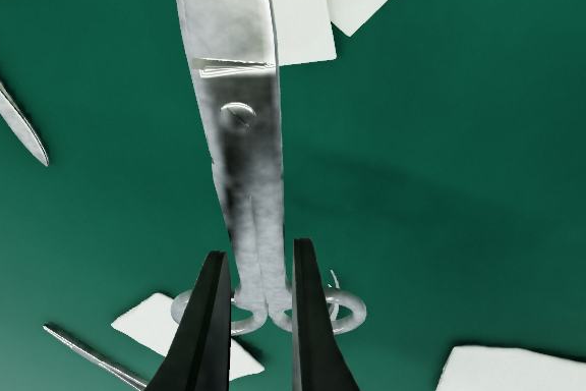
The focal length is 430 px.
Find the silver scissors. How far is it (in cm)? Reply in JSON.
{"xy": [235, 6], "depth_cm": 5.1}
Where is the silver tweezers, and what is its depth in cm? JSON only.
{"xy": [24, 129], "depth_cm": 16.7}
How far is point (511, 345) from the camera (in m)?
0.202
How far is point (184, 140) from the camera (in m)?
0.162
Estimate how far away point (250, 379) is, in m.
0.263
